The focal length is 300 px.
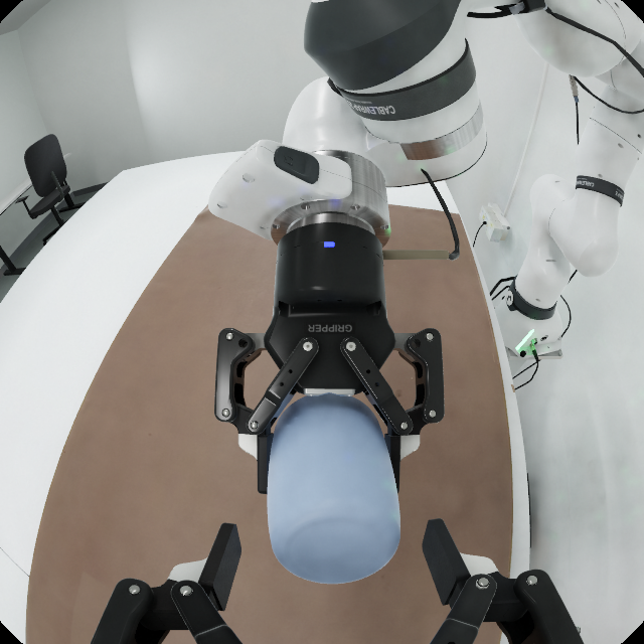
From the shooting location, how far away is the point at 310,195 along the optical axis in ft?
0.56

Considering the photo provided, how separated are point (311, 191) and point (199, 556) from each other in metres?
0.48

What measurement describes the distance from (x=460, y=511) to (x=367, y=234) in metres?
0.41

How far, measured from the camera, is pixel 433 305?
1.958 feet

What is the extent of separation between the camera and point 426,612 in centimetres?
26.2

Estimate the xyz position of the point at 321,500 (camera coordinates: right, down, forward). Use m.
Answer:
(0.000, 0.068, 0.102)

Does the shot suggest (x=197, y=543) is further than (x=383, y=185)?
Yes

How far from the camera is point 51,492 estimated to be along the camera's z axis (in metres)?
0.34

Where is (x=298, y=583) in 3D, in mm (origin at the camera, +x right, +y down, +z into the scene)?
(-32, 355, 304)

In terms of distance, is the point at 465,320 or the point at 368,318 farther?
the point at 465,320

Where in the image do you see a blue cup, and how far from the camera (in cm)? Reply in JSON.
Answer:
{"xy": [336, 524], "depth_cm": 9.9}

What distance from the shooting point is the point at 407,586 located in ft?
0.96

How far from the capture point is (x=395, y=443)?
0.547 ft

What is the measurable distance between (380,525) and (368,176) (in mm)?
199

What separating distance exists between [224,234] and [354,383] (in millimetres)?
718

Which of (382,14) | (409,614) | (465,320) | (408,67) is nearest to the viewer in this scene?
(382,14)

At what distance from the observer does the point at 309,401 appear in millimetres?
189

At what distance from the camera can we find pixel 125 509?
1.160ft
